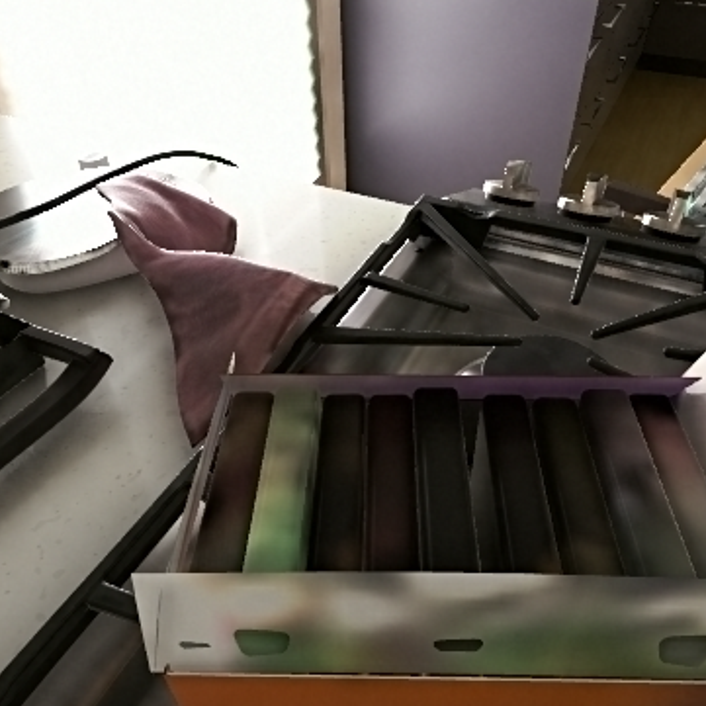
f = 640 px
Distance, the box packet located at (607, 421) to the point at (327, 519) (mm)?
My estimate is 80 millimeters.
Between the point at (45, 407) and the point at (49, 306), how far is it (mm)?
Around 146 millimeters, point to point.
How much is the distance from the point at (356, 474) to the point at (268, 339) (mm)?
It's about 214 millimeters.
